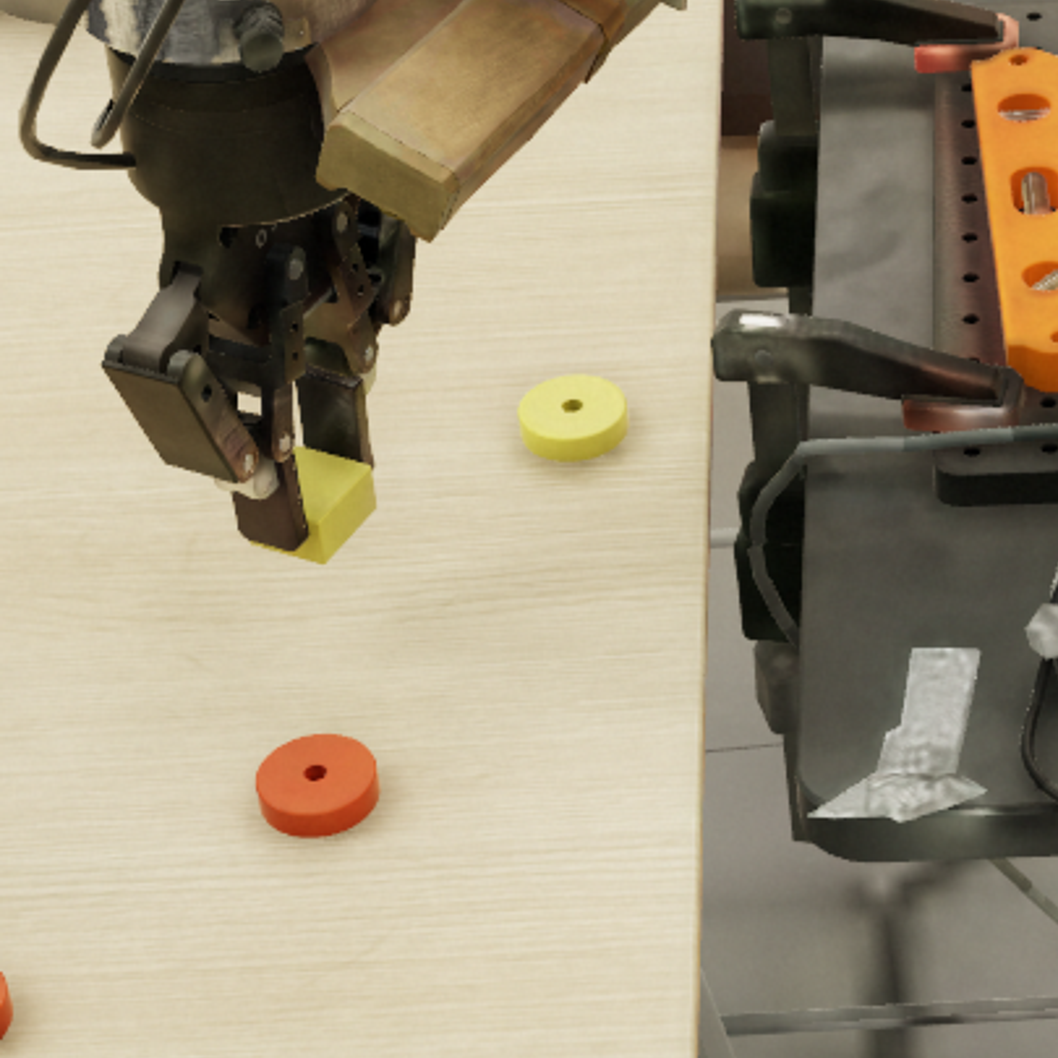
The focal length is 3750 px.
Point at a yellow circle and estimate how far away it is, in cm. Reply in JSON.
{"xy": [565, 419], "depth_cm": 124.3}
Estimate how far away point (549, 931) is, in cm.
107.1
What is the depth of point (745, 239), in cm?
181.1
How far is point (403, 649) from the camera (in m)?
1.172
